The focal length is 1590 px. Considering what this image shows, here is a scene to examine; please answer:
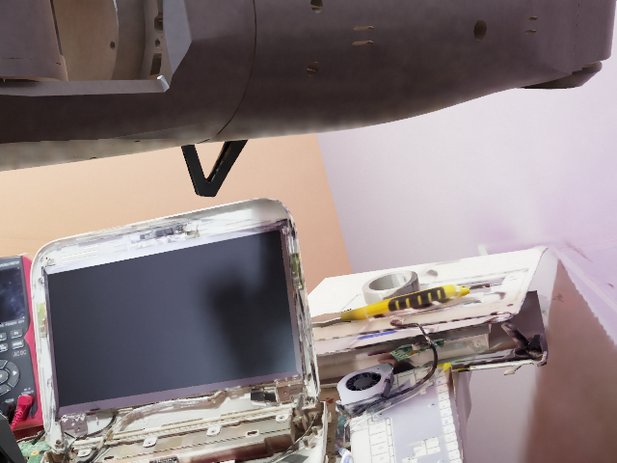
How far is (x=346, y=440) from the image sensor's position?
1398 millimetres

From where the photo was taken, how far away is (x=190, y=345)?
4.768 ft

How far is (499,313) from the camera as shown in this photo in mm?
1454

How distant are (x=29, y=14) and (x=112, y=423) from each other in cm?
85.7

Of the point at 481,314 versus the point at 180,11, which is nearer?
the point at 180,11

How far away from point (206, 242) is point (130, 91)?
806mm

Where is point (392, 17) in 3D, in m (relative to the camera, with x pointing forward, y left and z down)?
(0.769, -0.041, -0.103)

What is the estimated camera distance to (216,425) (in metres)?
1.429

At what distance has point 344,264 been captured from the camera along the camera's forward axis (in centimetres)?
200.9

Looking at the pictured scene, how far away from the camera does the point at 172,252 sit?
1.482 meters

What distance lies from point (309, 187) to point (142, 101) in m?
1.277

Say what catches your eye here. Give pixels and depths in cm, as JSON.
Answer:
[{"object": "grey laptop fan", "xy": [372, 379], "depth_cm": 143.2}, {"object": "flat rectangular panel", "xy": [320, 347], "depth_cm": 149.2}]

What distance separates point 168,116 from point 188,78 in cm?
1.9

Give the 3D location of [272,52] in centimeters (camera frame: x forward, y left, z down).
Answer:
(72.5, 1.7, -8.2)

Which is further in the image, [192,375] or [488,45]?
[192,375]

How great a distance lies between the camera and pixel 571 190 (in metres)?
1.549

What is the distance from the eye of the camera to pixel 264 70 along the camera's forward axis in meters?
0.726

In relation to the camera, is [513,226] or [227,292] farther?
[513,226]
